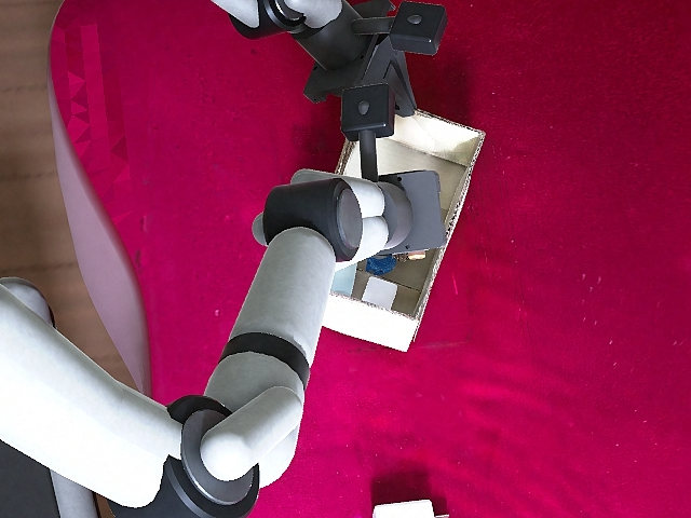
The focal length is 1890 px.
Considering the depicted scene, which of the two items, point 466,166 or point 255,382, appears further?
point 466,166

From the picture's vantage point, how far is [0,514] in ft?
6.167

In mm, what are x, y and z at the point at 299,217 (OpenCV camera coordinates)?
(-34, -31, 1407)

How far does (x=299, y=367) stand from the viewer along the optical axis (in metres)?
1.305

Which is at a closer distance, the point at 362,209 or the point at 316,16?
the point at 362,209

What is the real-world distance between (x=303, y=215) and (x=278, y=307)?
0.103 meters

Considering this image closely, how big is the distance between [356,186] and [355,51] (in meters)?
0.217

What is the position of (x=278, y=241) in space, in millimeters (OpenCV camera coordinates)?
(-50, -13, 1390)

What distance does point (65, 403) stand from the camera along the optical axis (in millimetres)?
1125

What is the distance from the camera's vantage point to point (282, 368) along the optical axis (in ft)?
4.228

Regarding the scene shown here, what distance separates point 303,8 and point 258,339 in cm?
42.0

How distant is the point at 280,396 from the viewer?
125.0 cm

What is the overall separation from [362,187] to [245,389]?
297 millimetres

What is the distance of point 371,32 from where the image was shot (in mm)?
1671

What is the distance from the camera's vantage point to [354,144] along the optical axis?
1745 millimetres

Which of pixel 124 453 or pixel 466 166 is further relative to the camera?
pixel 466 166

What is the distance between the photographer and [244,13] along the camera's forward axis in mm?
1611
